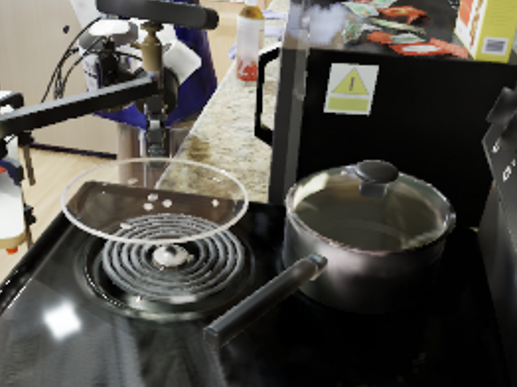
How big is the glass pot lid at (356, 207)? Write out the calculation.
Actual size ≈ 19.9 cm
Edges: (288, 207), (451, 207)
Size in pixels = 451 − 288 = 163 px
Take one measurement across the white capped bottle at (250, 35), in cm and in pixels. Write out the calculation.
Actual size ≈ 17.4 cm
Edges: (249, 80), (252, 6)
Size in pixels = √((252 − 249)² + (80 − 6)²) = 74 px
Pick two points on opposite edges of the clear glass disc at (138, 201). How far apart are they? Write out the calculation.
Actual size ≈ 25.6 cm
Edges: (61, 201), (248, 201)
Size in pixels = 248 − 61 = 187 px
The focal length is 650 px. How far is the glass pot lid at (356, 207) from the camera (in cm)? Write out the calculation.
Depth = focal length × actual size ÷ size in pixels = 650 × 19.9 ÷ 163 = 79.4 cm
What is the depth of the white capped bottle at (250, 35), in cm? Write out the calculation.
Depth = focal length × actual size ÷ size in pixels = 650 × 17.4 ÷ 74 = 152.8 cm
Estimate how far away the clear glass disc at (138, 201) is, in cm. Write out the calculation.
Depth = focal length × actual size ÷ size in pixels = 650 × 25.6 ÷ 187 = 89.0 cm
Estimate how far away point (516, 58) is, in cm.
91.7
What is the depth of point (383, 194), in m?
0.762
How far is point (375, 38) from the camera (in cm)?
94.1
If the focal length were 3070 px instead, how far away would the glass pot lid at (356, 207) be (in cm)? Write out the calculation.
Depth = focal length × actual size ÷ size in pixels = 3070 × 19.9 ÷ 163 = 374.8 cm
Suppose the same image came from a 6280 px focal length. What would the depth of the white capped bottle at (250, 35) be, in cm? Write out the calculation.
Depth = focal length × actual size ÷ size in pixels = 6280 × 17.4 ÷ 74 = 1476.6 cm
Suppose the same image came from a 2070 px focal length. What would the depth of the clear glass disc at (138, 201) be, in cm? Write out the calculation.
Depth = focal length × actual size ÷ size in pixels = 2070 × 25.6 ÷ 187 = 283.4 cm
